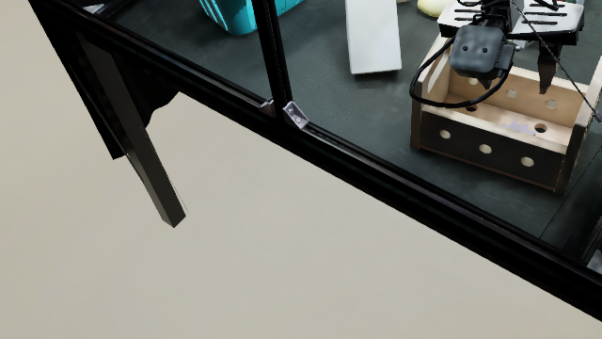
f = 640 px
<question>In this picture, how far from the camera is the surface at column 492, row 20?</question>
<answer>Roughly 66.1 centimeters</answer>
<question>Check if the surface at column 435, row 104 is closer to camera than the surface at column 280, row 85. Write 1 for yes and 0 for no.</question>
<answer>1</answer>
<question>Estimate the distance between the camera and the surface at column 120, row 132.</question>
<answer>Roughly 147.7 centimeters</answer>
